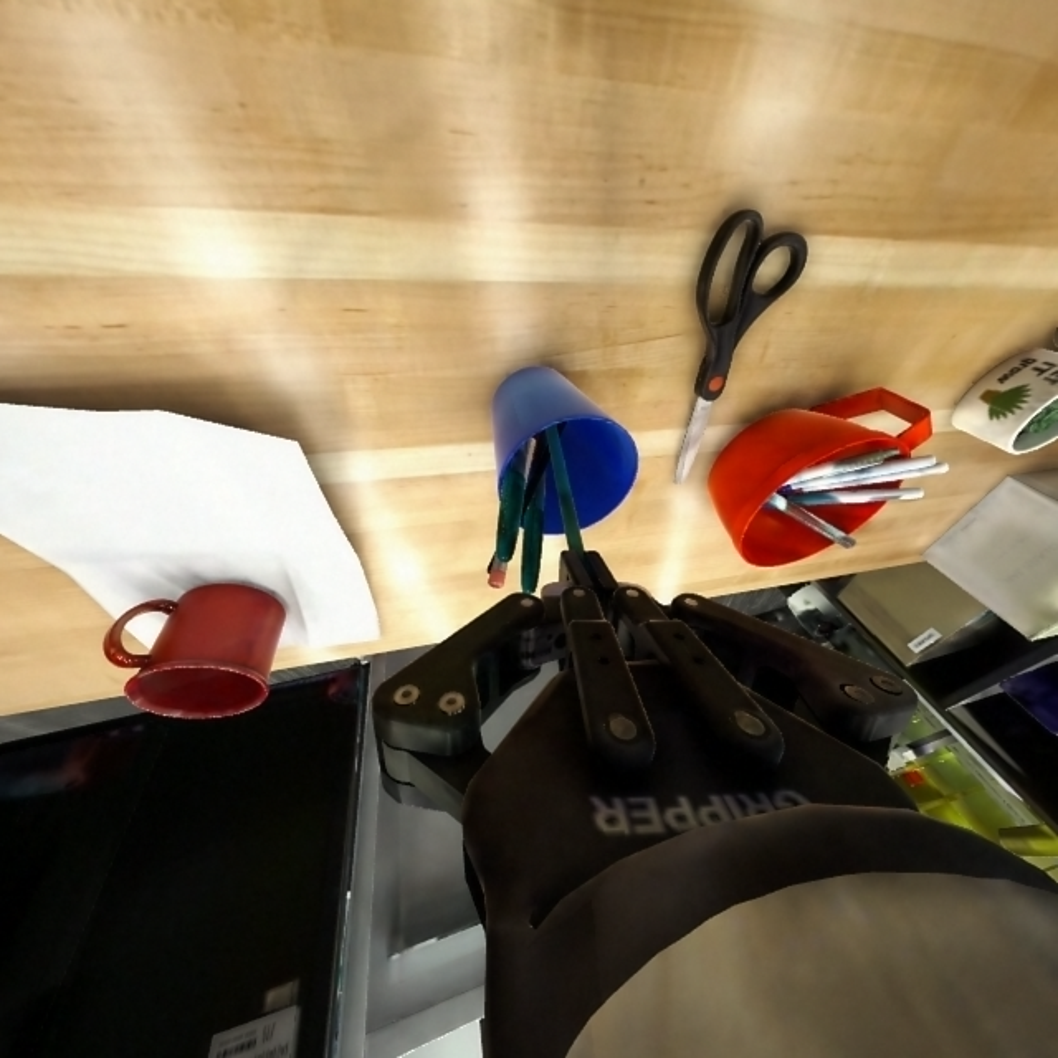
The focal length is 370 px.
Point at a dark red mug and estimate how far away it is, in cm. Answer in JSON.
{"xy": [184, 673], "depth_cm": 31.6}
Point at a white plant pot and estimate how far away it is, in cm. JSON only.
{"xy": [1012, 405], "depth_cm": 33.0}
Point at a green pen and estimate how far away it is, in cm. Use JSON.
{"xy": [566, 506], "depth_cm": 18.7}
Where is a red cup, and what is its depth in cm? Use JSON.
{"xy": [767, 534], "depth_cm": 37.1}
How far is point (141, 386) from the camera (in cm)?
21.1
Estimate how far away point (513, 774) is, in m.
0.066
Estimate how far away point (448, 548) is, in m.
0.353
